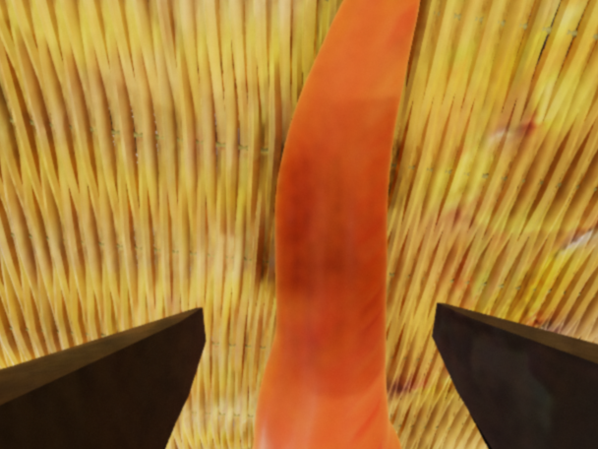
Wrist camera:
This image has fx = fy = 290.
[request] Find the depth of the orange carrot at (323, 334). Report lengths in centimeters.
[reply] Roughly 6.5 cm
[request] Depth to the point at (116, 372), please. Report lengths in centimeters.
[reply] Roughly 4.2 cm
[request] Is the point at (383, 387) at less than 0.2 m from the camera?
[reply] Yes
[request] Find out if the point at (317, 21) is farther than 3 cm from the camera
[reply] Yes
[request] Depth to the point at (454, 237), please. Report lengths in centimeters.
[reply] Roughly 8.9 cm
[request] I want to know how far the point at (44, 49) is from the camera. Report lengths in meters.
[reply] Roughly 0.071 m
